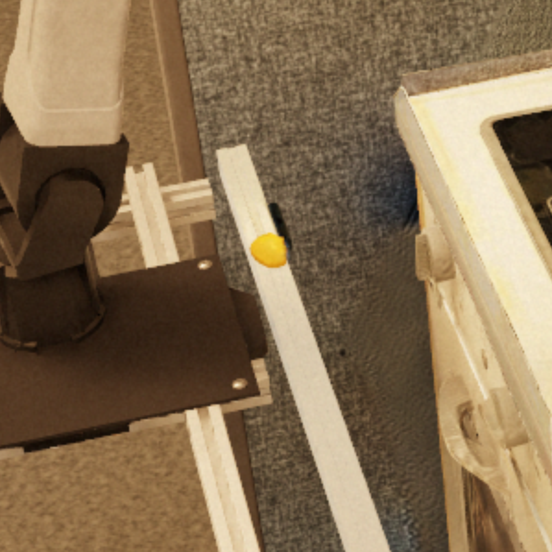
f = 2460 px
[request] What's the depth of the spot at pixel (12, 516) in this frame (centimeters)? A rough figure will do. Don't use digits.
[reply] two hundred forty-three centimetres
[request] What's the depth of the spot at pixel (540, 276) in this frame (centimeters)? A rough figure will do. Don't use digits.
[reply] one hundred fifty-two centimetres
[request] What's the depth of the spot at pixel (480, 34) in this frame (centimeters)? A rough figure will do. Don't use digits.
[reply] one hundred eighty-five centimetres
